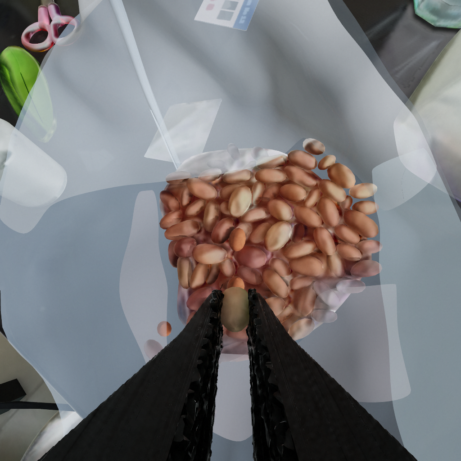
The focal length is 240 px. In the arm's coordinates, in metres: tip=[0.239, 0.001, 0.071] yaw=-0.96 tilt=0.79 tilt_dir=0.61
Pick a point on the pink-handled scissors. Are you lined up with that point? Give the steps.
Pink-handled scissors: at (44, 19)
Where the gripper would land, going straight down: (235, 302)
Offset right in the image ≈ -0.190 m
Offset up in the image ≈ 0.257 m
Image right, in the arm's axes = (cos(yaw), sin(yaw)) = (cos(-0.96), sin(-0.96)) = (0.574, -0.819)
Image up, in the arm's axes = (-sin(yaw), cos(yaw)) = (0.819, 0.574)
Move = offset right × image right + offset up × image up = -0.190 × (0.574, -0.819) + 0.257 × (0.819, 0.574) = (0.101, 0.303) m
Goal = tip + move = (0.239, 0.001) + (0.101, 0.303) = (0.340, 0.304) m
Length of the move = √(0.101² + 0.303²) = 0.319 m
Lined up (within 0.02 m)? 0.319 ≥ 0.02, so no
